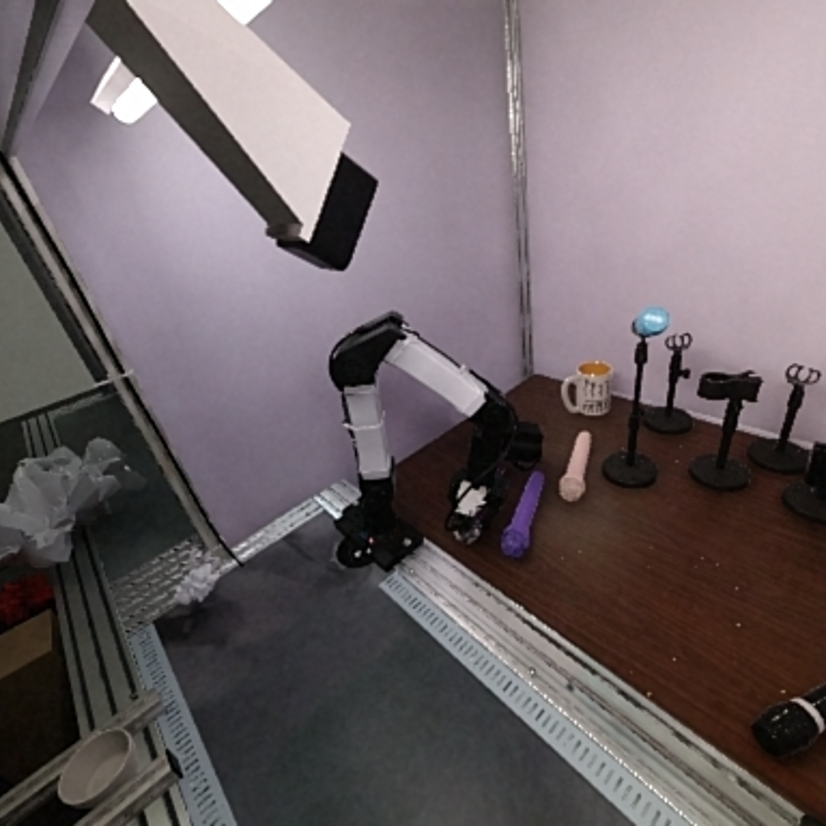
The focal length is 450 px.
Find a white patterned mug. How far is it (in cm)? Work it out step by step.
Position in the image: (596, 386)
Opposite edges: (587, 361), (587, 415)
Size in pixels = 415 − 361 = 54 px
Physical size ≈ 14.4 cm
Distance = focal length × physical size ÷ size in pixels = 450 × 14.4 ÷ 54 = 120.0 cm
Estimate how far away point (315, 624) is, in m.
0.770
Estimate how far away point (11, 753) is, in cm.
83.9
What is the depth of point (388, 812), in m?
0.538
